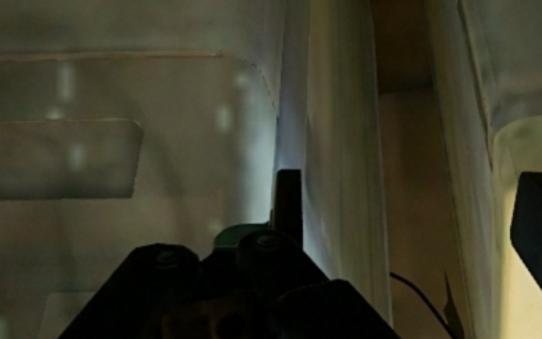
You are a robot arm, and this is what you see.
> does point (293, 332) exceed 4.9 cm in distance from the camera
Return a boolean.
true
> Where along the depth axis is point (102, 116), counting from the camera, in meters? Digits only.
0.236
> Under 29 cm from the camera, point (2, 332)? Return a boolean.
true
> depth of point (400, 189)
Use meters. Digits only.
1.277
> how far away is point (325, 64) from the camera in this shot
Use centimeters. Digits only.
46.5
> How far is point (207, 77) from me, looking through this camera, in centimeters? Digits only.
24.1
